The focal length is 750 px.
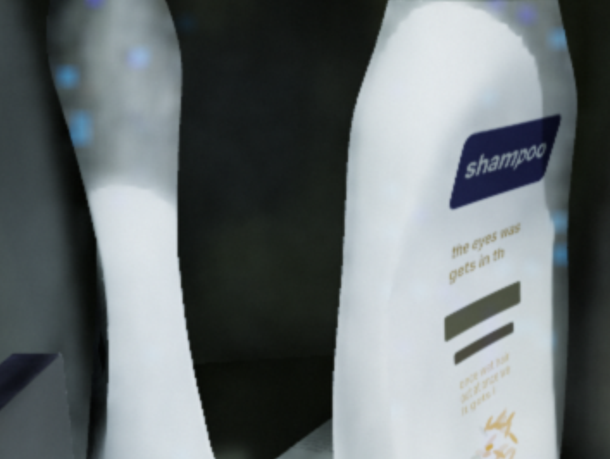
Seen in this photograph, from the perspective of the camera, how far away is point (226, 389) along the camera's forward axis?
1.265 ft

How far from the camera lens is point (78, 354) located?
32.1cm

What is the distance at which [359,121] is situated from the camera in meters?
0.199

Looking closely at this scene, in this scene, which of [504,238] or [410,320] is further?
[504,238]

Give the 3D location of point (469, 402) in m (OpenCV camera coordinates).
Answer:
(0.052, 0.054, 0.233)

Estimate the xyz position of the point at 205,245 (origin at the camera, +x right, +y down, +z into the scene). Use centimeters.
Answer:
(-5.0, 0.8, 39.0)

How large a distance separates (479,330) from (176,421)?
10.1cm

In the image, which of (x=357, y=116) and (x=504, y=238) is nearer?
(x=357, y=116)

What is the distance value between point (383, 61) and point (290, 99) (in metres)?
0.179

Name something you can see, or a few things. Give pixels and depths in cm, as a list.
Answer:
- white bottle [464, 423]: 23.2 cm

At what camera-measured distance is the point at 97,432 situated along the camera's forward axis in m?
0.287

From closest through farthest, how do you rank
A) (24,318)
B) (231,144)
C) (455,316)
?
(455,316) → (24,318) → (231,144)

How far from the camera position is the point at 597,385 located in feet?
0.862

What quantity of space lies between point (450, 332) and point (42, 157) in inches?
6.19

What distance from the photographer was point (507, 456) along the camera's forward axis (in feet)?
0.813

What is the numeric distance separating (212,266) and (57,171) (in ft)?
0.375

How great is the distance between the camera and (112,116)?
218 millimetres

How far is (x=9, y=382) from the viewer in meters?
0.107
